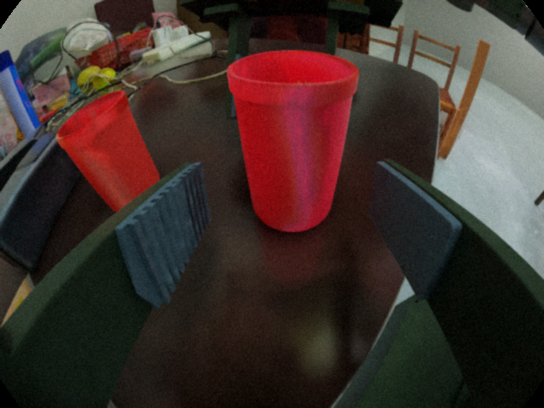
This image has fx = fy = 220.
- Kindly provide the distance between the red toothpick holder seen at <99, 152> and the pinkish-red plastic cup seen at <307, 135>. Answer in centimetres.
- ~10.6 cm.
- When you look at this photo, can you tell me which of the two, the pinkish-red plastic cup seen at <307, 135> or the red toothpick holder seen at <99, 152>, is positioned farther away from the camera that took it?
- The red toothpick holder.
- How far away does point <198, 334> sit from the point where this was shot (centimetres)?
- ~8.4 cm.
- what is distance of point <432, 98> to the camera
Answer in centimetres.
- ~23.2 cm.
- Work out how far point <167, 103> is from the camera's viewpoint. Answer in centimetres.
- ~23.7 cm.
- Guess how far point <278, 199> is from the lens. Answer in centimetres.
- ~9.6 cm.
